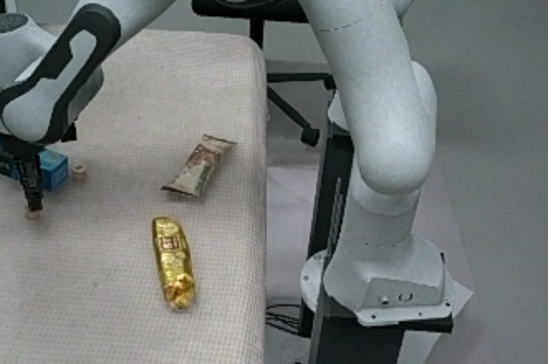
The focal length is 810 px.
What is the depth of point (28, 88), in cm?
109.6
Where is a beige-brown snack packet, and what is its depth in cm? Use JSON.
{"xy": [197, 169], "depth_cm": 153.1}
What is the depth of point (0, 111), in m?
1.12
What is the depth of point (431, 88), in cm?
118.8
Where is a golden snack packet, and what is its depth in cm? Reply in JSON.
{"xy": [173, 245], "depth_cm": 134.1}
